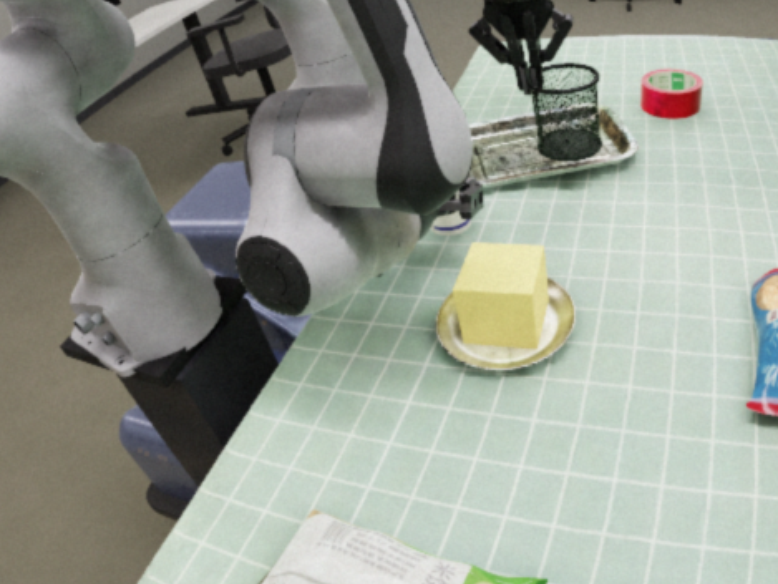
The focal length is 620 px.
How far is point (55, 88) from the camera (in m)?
0.514
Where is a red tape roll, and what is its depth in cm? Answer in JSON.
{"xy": [657, 92], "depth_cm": 77.2}
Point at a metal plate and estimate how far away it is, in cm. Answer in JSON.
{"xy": [448, 335], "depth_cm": 59.2}
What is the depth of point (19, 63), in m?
0.484
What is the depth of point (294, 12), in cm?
87.1
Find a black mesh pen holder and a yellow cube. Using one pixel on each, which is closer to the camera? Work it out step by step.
Black mesh pen holder: at (591, 143), depth: about 70.3 cm
Yellow cube: at (513, 307), depth: about 52.3 cm
Compare the depths: 52.3 < 70.3
Closer: yellow cube
